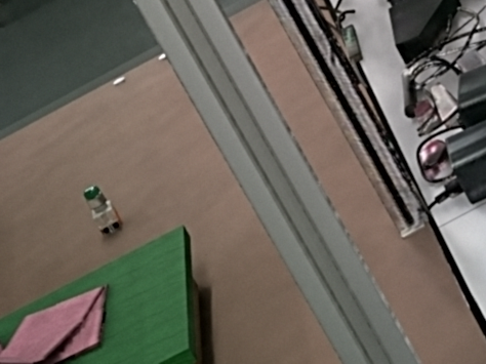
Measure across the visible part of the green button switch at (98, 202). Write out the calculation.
Actual size ≈ 7.4 cm
Edges: (90, 186), (112, 230)
Size in pixels = √((112 − 90)² + (230 − 186)²) = 49 px
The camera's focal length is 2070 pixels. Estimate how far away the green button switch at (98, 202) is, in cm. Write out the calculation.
Depth = focal length × actual size / size in pixels = 2070 × 7.4 / 49 = 312.6 cm
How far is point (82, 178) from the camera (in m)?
3.320
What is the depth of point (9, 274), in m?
3.099
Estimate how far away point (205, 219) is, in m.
2.921
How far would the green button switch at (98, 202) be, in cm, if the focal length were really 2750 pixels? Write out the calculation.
Depth = focal length × actual size / size in pixels = 2750 × 7.4 / 49 = 415.3 cm
